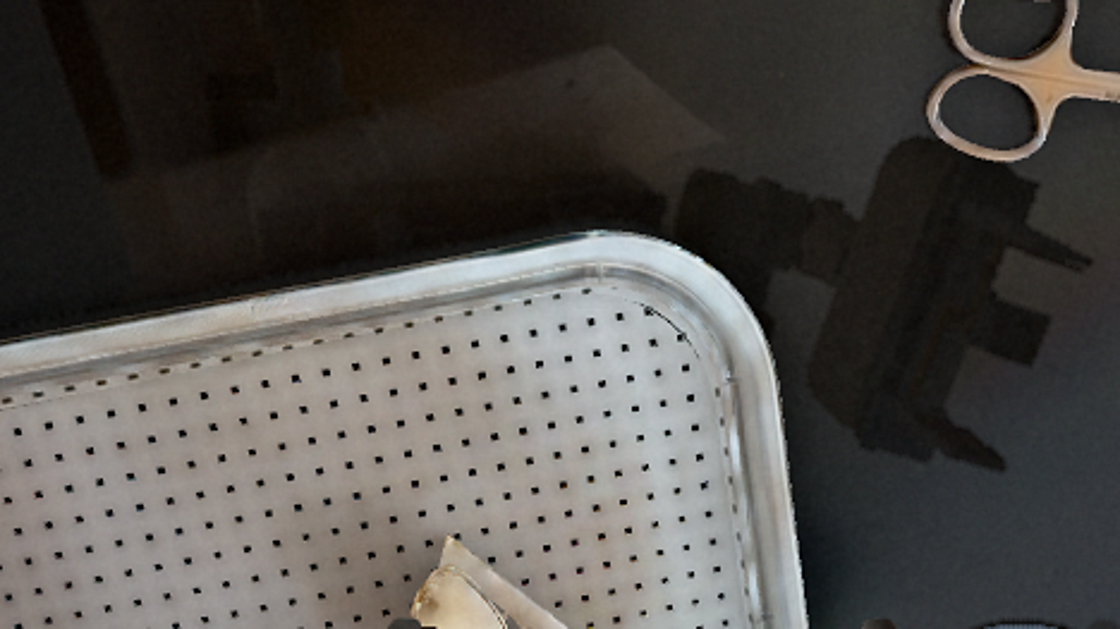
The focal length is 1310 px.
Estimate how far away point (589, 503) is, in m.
0.290
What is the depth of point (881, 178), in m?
0.280
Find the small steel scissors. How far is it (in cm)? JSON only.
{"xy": [1049, 82], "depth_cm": 27.6}
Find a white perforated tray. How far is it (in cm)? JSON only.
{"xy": [202, 336], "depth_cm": 26.1}
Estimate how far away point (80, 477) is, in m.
0.271
